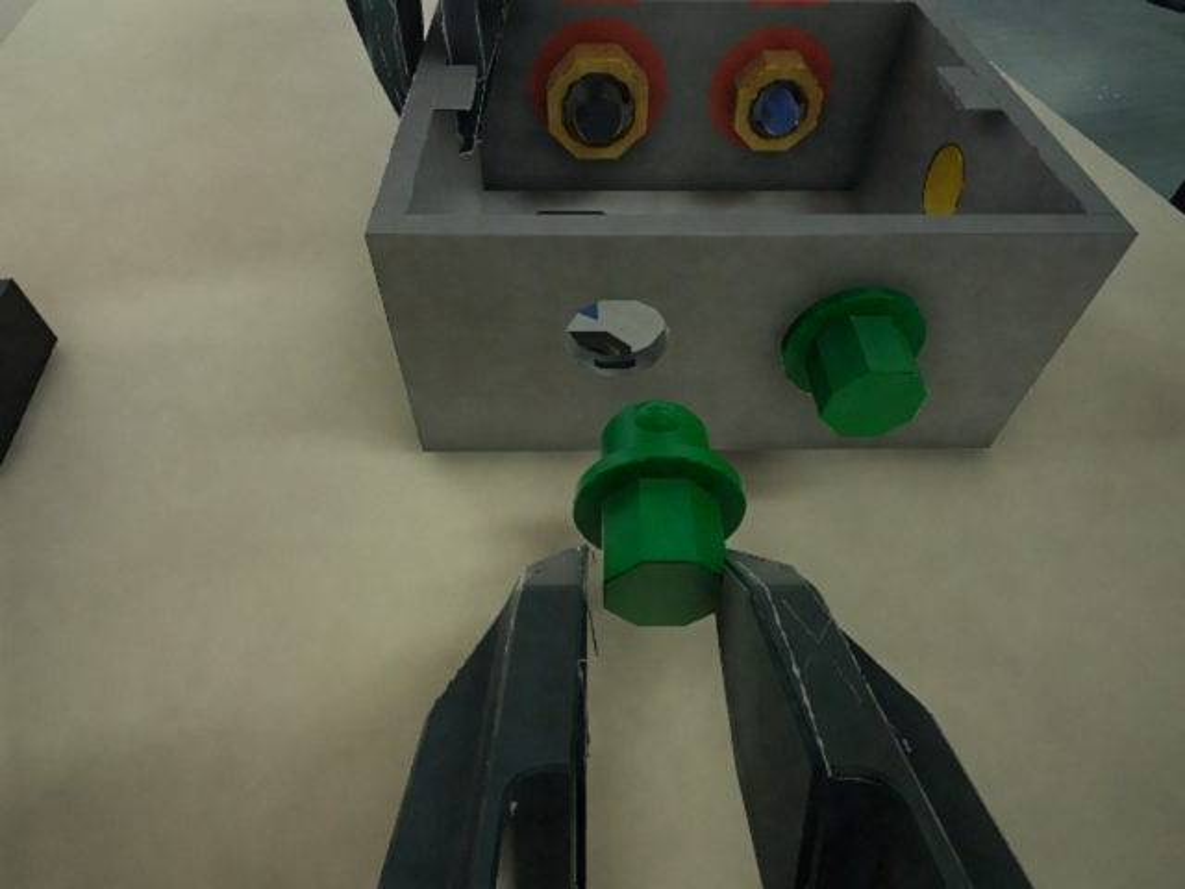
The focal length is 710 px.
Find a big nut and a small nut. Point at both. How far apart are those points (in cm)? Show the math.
Big nut: pixel (591, 60), depth ≈ 18.3 cm
Small nut: pixel (748, 84), depth ≈ 18.9 cm
Difference in the image plane ≈ 4.2 cm
Depth difference = 18.9 - 18.3 = 0.6 cm
Total distance = sqrt(difference in the image plane^2 + depth difference^2) = sqrt(4.2^2 + 0.6^2) = 4.2 cm
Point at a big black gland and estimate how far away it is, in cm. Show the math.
Pixel: (589, 112)
Edge pixels: (566, 108), (631, 108)
Apparent size = 631 - 566 = 65 px
Physical size ≈ 1.7 cm
Distance from the camera = focal length * physical size / apparent size = 710 * 1.7 / 65 = 18.6 cm
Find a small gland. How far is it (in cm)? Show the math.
Pixel: (776, 102)
Edge pixels: (762, 127), (794, 85)
Apparent size = sqrt((794 - 762)^2 + (127 - 85)^2) = 53 px
Physical size ≈ 1.4 cm
Distance from the camera = focal length * physical size / apparent size = 710 * 1.4 / 53 = 18.8 cm
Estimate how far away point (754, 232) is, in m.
0.117
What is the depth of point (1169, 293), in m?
0.201
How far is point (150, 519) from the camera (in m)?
0.148
